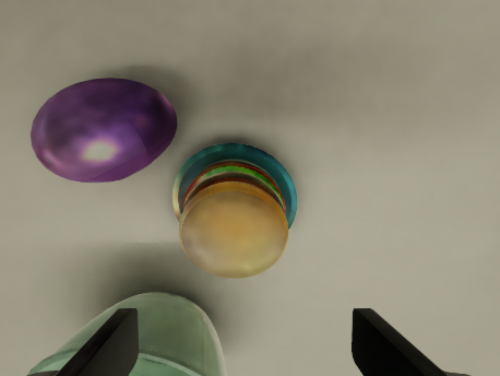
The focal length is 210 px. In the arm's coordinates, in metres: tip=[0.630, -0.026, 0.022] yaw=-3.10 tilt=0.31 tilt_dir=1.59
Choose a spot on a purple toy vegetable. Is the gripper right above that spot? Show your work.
Purple toy vegetable: pixel (127, 110)
Spot straight below the gripper: (243, 267)
Gap right in the picture: about -0.061 m
Gap up in the picture: about 0.088 m
Picture right, in the arm's axes = (cos(yaw), sin(yaw)) = (cos(-3.10), sin(-3.10)) = (-0.999, -0.042)
Picture up, in the arm's axes = (-sin(yaw), cos(yaw)) = (0.042, -0.999)
Move = gap right * picture right + gap up * picture up = -0.061 * (-0.999, -0.042) + 0.088 * (0.042, -0.999) = (0.065, -0.085) m
New position = tip + move = (0.630, -0.026) + (0.065, -0.085) = (0.695, -0.111) m
Length of the move = sqrt(0.065^2 + (-0.085)^2) = 0.107 m
Lined up (within 0.02 m)? 0.107 >= 0.02, so no
